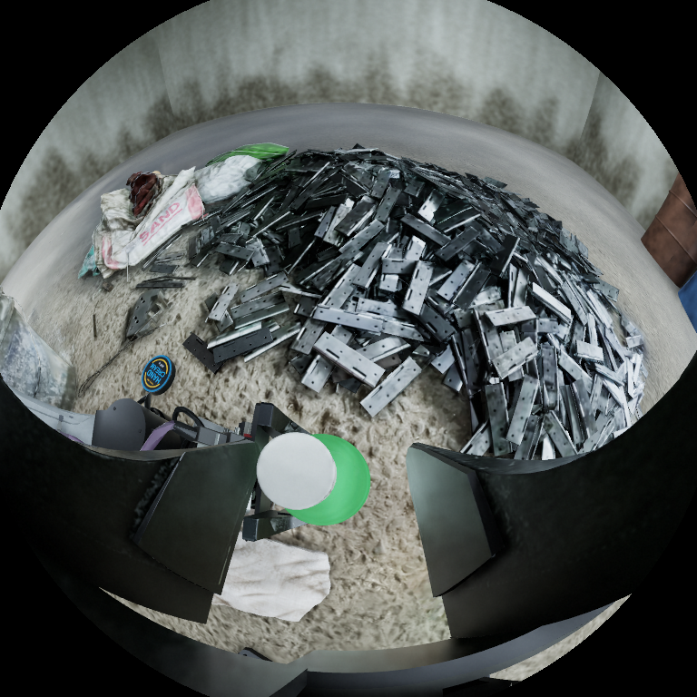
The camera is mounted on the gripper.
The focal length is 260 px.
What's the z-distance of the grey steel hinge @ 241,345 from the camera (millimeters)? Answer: 466 millimeters.
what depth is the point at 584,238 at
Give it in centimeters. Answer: 79.0 centimeters.
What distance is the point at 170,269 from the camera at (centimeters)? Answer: 61.7 centimeters.
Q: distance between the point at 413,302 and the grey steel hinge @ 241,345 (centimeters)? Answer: 33.4 centimeters.
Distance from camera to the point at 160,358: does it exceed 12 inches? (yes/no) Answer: Yes.
